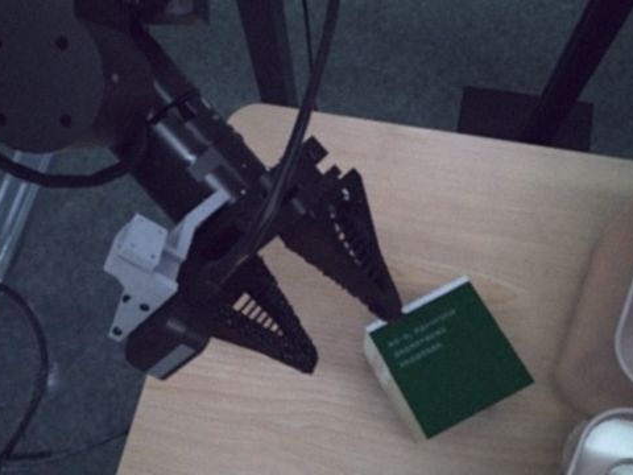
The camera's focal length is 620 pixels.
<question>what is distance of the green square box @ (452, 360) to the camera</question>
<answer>15.0 in</answer>
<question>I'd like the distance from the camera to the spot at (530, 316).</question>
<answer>18.6 in</answer>
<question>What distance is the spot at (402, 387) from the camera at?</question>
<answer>14.8 in</answer>
